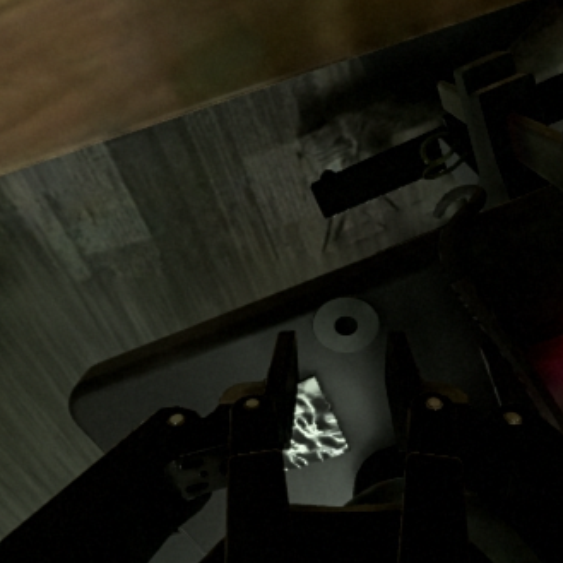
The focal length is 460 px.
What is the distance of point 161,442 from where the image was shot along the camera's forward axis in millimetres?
111

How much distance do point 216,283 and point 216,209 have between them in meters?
0.177

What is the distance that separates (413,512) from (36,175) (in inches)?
42.58

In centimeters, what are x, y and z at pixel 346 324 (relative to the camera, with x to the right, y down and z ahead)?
(2.6, 1.6, 17.1)

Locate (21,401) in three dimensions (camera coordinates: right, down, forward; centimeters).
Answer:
(-67.1, 32.2, 131.3)

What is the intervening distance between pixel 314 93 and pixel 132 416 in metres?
0.786

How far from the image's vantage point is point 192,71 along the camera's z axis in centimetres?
21.5

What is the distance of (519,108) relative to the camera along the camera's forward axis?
17.4 cm

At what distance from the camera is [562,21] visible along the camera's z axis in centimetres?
75.7

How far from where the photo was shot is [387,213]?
3.130ft

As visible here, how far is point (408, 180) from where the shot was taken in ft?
2.669

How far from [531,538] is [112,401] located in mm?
162

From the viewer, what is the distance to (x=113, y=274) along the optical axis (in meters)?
1.096

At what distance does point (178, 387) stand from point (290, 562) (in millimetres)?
125

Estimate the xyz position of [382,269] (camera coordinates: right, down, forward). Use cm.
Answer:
(3.8, -0.4, 16.1)

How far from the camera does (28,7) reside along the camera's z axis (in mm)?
211

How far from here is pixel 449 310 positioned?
16.3 cm
